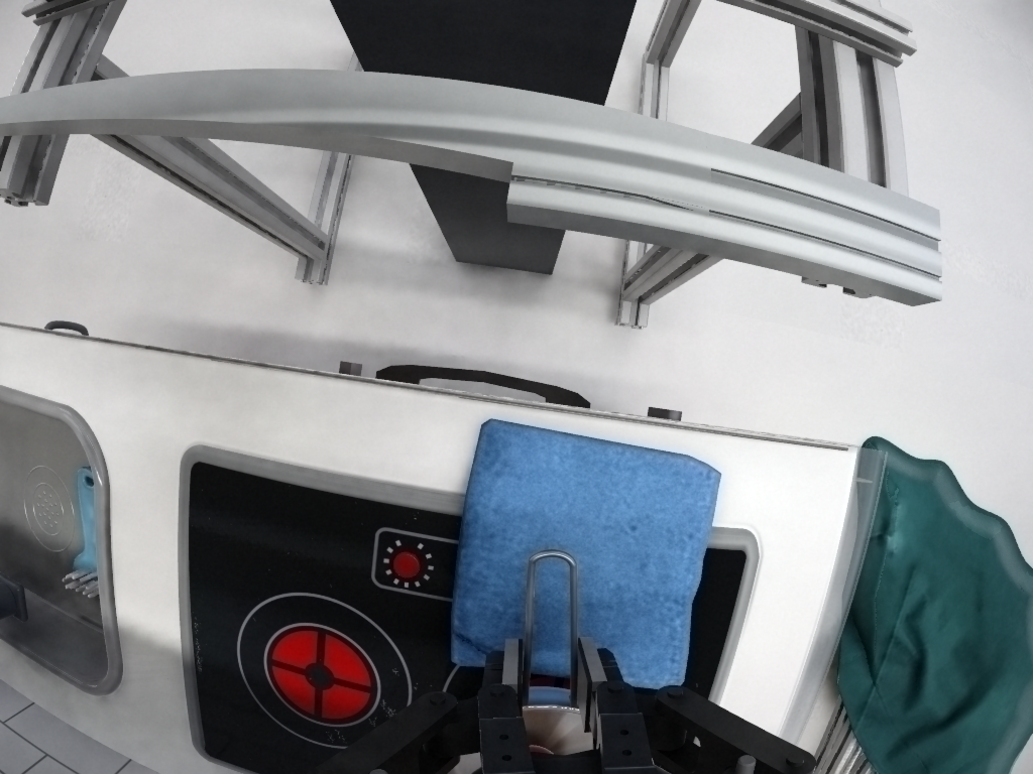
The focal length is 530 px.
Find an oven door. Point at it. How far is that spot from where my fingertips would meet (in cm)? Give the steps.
Where the fingertips would meet: pixel (549, 667), depth ≈ 18.5 cm
Oven door: pixel (408, 374), depth ≈ 40.1 cm
Forward = object depth - fingertip depth = 40.1 - 18.5 = 21.6 cm
Right of the fingertips ≈ -9.6 cm
Down from the fingertips ≈ -11.7 cm
Distance = √(forward² + right² + down²) = √(21.6² + (-9.6)² + (-11.7)²) = 26.4 cm
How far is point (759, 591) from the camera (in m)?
0.23
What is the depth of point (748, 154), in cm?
16.6
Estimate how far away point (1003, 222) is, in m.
0.75
